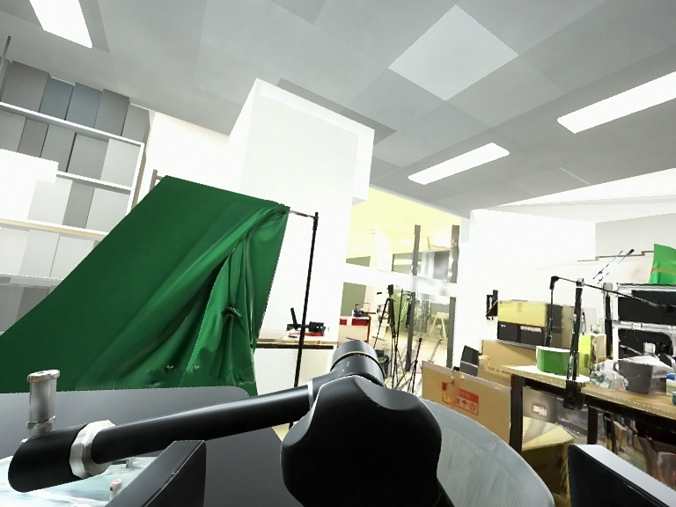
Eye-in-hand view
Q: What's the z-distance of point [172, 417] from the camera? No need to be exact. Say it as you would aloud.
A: twenty centimetres
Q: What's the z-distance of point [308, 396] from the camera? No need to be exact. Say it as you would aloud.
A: nineteen centimetres
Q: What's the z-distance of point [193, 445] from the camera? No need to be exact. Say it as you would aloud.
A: seven centimetres
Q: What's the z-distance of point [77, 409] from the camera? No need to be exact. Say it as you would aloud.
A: sixty-one centimetres
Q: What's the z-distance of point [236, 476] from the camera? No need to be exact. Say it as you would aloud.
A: forty-six centimetres
